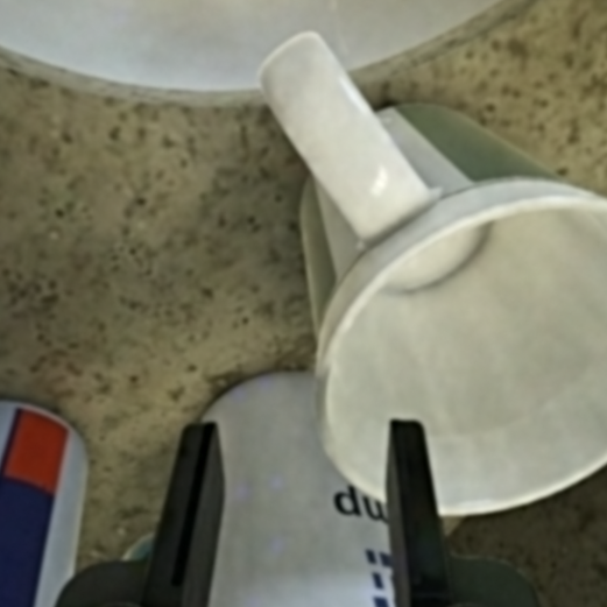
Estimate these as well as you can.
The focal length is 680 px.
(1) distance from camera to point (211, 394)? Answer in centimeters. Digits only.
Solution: 27.7
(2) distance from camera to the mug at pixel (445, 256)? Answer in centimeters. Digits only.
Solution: 24.6
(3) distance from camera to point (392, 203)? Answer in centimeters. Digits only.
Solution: 13.9
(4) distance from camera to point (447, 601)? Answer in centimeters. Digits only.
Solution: 9.5
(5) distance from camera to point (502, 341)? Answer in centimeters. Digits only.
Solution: 21.6
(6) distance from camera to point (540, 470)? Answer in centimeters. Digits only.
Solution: 18.5
